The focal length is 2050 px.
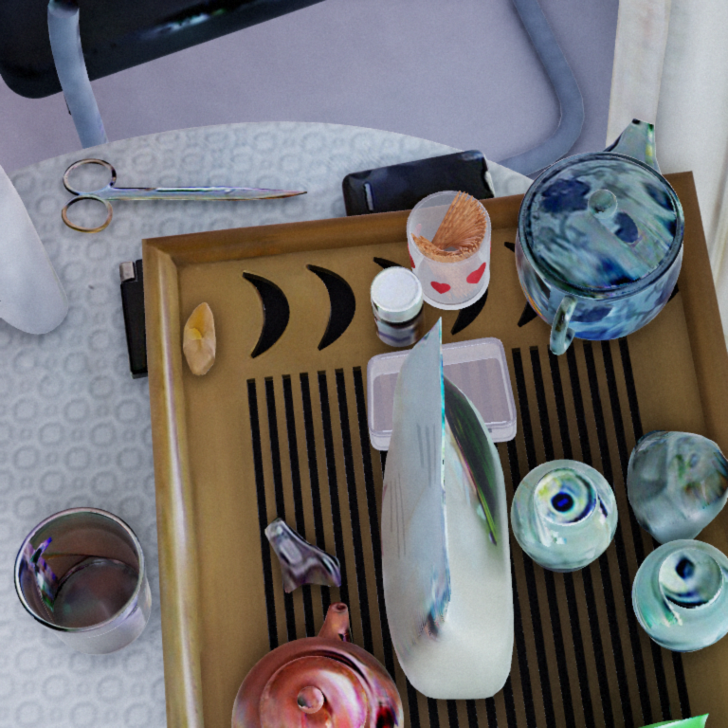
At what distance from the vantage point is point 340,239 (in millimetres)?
1196

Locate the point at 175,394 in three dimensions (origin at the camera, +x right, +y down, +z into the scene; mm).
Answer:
(-106, 17, 1161)

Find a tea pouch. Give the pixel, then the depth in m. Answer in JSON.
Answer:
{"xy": [466, 578], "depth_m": 0.975}

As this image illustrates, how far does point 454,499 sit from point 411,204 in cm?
31.4

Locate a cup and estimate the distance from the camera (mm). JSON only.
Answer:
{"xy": [77, 596], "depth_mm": 1181}

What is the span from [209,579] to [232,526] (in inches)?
1.28

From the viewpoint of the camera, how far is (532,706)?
1.104 meters

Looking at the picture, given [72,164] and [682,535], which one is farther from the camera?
[72,164]

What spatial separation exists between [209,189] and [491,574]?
390 mm

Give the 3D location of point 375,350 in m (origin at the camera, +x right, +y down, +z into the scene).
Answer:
(0.007, -0.008, 1.171)

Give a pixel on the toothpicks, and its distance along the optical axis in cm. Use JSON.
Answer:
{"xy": [464, 224], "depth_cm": 114.3}

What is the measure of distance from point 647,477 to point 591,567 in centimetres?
5.8

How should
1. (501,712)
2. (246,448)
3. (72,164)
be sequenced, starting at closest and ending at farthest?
(501,712), (246,448), (72,164)

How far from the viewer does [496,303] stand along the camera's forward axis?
117.8 cm

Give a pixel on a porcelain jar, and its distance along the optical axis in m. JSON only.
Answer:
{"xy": [662, 606], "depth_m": 1.042}

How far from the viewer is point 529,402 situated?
1.151 meters

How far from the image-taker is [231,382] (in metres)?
1.168

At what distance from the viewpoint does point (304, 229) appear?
3.928 feet

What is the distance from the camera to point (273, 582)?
44.00 inches

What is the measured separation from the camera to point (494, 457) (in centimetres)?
105.5

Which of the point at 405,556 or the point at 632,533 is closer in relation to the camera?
the point at 405,556
